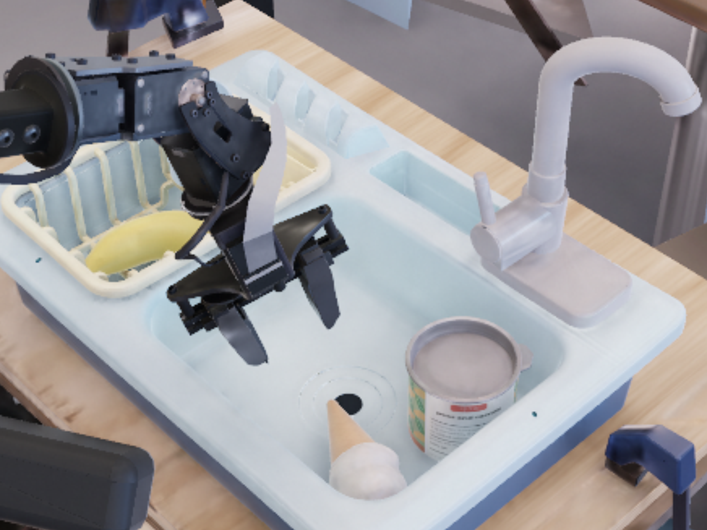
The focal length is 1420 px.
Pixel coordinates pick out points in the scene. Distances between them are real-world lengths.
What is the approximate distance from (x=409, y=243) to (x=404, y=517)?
0.725 feet

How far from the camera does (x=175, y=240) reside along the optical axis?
36.13 inches

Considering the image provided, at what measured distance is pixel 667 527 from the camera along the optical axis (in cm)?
86.5

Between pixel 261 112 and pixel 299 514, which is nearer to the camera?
pixel 299 514

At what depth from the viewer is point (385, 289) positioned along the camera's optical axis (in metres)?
0.92

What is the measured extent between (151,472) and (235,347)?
0.34 m

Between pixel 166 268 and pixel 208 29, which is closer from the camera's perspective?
pixel 166 268

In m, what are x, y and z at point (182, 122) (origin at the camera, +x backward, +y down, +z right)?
(-0.687, -0.069, -0.083)

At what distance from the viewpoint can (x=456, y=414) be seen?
0.79 m

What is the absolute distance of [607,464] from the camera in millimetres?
851

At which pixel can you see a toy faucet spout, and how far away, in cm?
(545, 164), 81.4 cm

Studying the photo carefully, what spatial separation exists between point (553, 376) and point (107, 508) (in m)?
0.41

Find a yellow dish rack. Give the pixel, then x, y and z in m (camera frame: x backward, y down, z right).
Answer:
[94, 279], at (-0.847, 0.009, -0.154)

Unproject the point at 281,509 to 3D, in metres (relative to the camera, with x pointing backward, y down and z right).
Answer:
(-0.737, 0.126, -0.037)

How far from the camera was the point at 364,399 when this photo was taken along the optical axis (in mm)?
864

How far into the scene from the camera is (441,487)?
2.434 ft

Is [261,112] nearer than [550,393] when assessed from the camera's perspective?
No

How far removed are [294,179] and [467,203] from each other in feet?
0.38

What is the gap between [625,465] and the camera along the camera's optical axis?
84.4 centimetres
